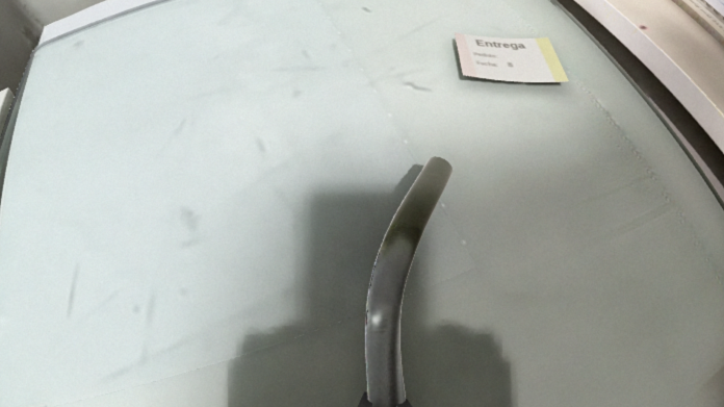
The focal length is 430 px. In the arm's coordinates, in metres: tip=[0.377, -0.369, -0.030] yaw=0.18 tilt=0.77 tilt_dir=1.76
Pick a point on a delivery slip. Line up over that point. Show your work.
Delivery slip: at (522, 60)
Where the gripper would land: (378, 406)
Error right in the picture: about 0.083 m
Error up in the picture: about 0.166 m
Picture right, in the arm's axes = (cos(yaw), sin(yaw)) = (cos(0.18), sin(0.18)) = (0.984, 0.179)
Picture up, in the arm's axes = (-sin(yaw), cos(yaw)) = (-0.179, 0.984)
Move = error right * picture right + error up * picture up = 0.083 * (0.984, 0.179) + 0.166 * (-0.179, 0.984) = (0.052, 0.178) m
Target = tip + move = (0.377, -0.369) + (0.052, 0.178) = (0.429, -0.191) m
Length of the move = sqrt(0.052^2 + 0.178^2) = 0.185 m
Lined up before the move (within 0.02 m)? 0.185 >= 0.02, so no
